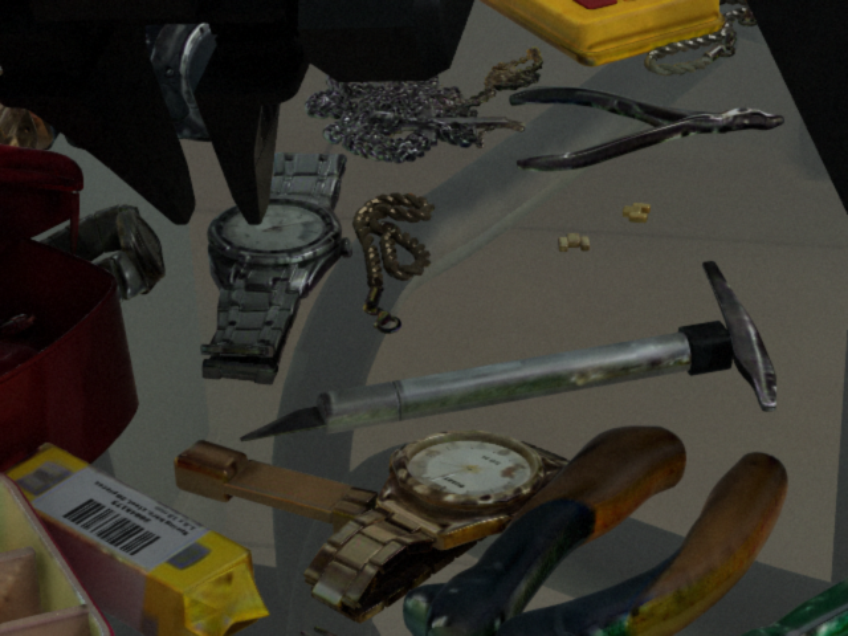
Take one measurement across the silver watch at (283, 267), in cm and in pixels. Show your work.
True span ≈ 3.9 cm
Opposite edges: (209, 263), (327, 270)
Span in the image = √((327 − 209)² + (270 − 263)²) = 118 px
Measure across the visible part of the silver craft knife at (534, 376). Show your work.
True span ≈ 14.6 cm
Opposite edges: (278, 419), (732, 343)
Span in the image = √((732 − 278)² + (419 − 343)²) = 460 px
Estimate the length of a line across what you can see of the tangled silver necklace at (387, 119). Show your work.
True span ≈ 7.8 cm
Opposite edges: (316, 118), (519, 121)
Span in the image = √((519 − 316)² + (121 − 118)²) = 203 px
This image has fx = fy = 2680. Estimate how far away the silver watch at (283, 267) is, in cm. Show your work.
Distance = focal length × true span ÷ span in the image = 2680 × 3.9 ÷ 118 = 88.6 cm
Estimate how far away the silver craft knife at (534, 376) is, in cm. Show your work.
Distance = focal length × true span ÷ span in the image = 2680 × 14.6 ÷ 460 = 85.1 cm
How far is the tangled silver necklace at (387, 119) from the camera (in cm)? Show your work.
Distance = focal length × true span ÷ span in the image = 2680 × 7.8 ÷ 203 = 103.0 cm
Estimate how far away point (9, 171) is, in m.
0.85
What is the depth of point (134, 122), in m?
0.80
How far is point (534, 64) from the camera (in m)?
1.06
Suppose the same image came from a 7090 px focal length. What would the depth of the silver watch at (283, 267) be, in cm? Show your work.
Distance = focal length × true span ÷ span in the image = 7090 × 3.9 ÷ 118 = 234.3 cm
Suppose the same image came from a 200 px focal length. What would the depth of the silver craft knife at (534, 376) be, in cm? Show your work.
Distance = focal length × true span ÷ span in the image = 200 × 14.6 ÷ 460 = 6.3 cm
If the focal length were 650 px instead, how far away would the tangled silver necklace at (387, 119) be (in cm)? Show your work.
Distance = focal length × true span ÷ span in the image = 650 × 7.8 ÷ 203 = 25.0 cm
